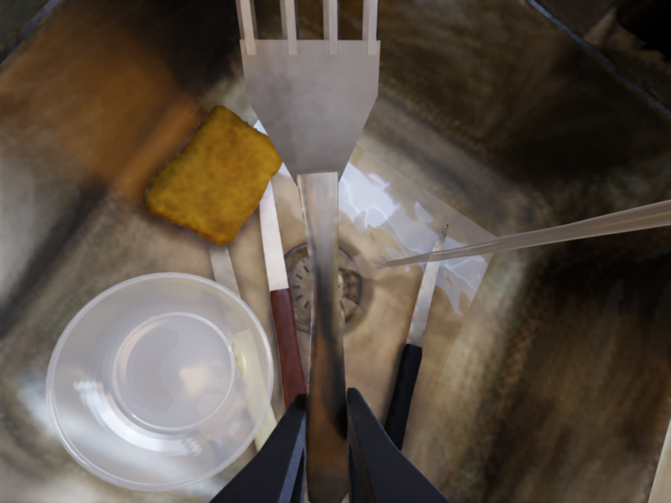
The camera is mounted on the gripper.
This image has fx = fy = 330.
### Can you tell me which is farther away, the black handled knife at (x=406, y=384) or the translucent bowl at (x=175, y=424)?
The black handled knife is farther.

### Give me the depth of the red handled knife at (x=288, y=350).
It's roughly 9.1 inches from the lens.

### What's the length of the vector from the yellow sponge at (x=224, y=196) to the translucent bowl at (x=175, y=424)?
About 6.0 inches.

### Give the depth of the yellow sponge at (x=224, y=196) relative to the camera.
It's about 8.4 inches away.

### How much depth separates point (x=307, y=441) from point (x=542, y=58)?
I'd say 3.8 inches.

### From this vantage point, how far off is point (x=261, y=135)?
Depth: 8.9 inches.

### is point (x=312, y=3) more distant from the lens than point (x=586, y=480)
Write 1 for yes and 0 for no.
1

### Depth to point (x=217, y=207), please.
Its depth is about 8.4 inches.

